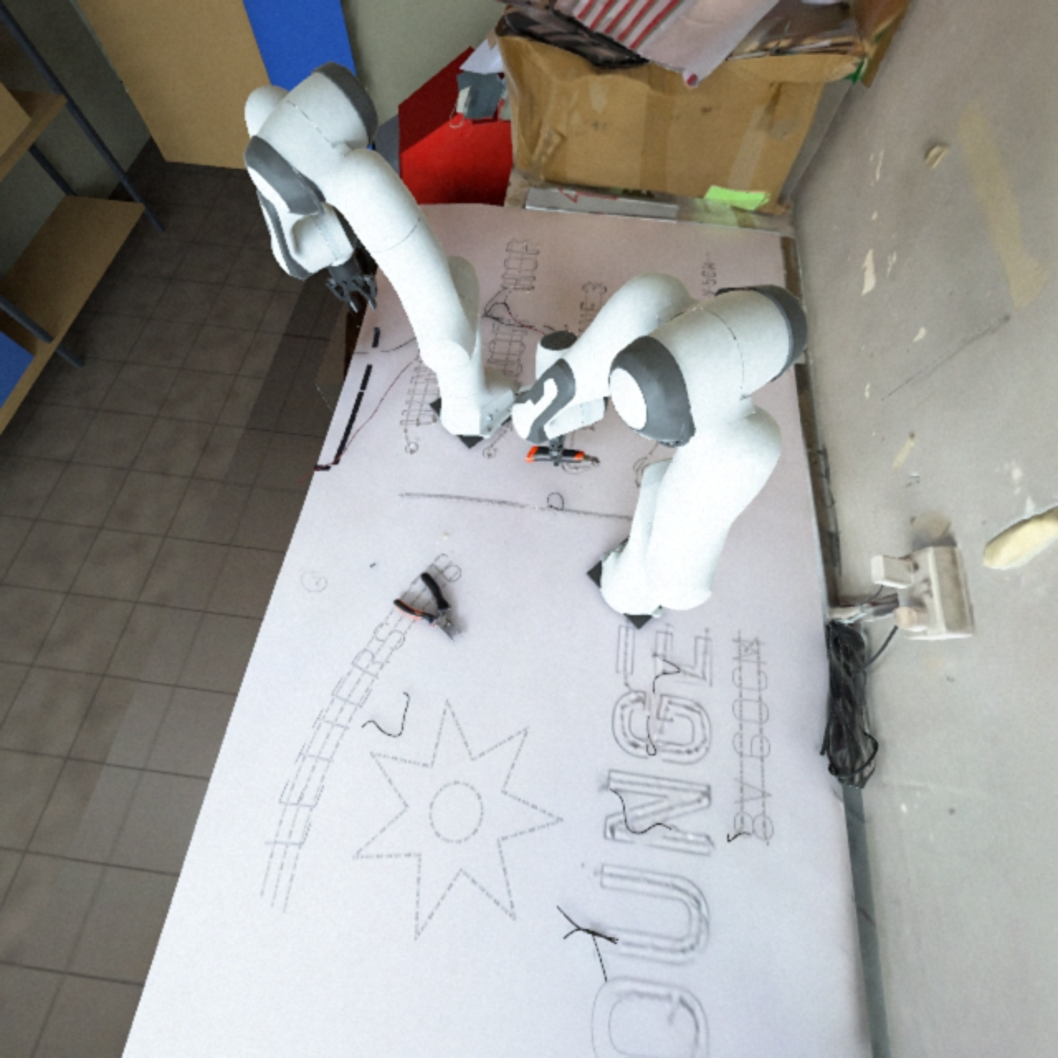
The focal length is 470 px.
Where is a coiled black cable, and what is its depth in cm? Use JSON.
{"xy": [843, 700], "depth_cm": 97.6}
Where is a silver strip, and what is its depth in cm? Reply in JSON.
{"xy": [584, 204], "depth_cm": 157.0}
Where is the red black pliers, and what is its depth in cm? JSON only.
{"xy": [443, 605], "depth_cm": 104.8}
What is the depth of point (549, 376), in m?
0.707
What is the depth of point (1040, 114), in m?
0.743
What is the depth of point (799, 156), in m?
1.410
